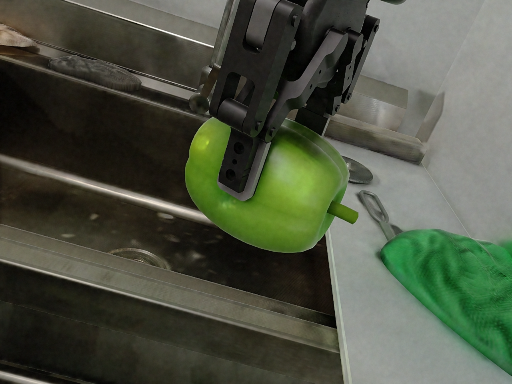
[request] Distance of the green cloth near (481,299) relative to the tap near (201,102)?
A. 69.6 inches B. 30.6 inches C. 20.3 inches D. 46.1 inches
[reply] C
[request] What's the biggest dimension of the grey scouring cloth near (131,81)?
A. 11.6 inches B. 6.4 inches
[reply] B
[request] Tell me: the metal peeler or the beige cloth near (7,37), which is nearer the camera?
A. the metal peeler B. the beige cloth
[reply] A
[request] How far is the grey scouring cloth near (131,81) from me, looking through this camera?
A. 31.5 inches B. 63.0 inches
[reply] A
